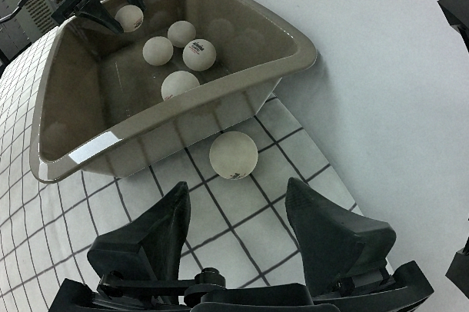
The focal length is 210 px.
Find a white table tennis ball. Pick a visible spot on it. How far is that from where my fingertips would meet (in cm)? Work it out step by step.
Where the fingertips would meet: pixel (239, 192), depth: about 12.4 cm
White table tennis ball: pixel (234, 146), depth: about 15.2 cm
Forward = object depth - fingertip depth = 15.2 - 12.4 = 2.8 cm
Right of the fingertips: about -0.2 cm
Down from the fingertips: about -3.1 cm
Straight-line distance = sqrt(forward^2 + right^2 + down^2) = sqrt(2.8^2 + (-0.2)^2 + (-3.1)^2) = 4.2 cm
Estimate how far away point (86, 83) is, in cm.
20.2
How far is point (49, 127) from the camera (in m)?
0.114
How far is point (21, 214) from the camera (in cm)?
16.8
